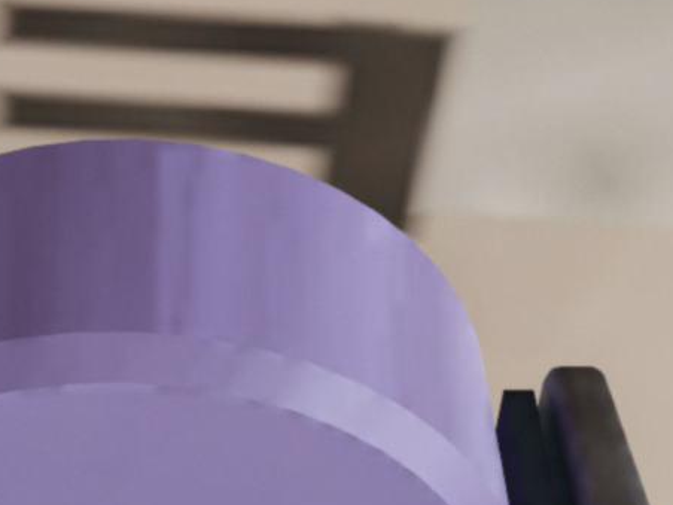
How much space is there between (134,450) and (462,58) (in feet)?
0.13

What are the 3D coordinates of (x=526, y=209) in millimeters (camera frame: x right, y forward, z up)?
(14, 128, 3)

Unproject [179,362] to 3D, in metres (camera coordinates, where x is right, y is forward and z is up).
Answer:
(-0.008, 0.091, -0.006)

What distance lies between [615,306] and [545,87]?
22mm

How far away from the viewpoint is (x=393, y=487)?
0.321 ft

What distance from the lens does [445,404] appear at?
0.10 metres

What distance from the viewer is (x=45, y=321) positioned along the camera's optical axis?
9.2 cm

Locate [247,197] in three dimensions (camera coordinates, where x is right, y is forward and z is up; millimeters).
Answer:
(-5, 102, 3)

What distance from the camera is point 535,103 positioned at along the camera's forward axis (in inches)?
4.78

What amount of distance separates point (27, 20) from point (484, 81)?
0.103 feet

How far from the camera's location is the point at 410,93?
0.12 metres

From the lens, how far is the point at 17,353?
0.298 feet

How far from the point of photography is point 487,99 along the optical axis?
0.12 m

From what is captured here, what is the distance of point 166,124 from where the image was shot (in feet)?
0.39

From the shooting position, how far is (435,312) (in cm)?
10.8
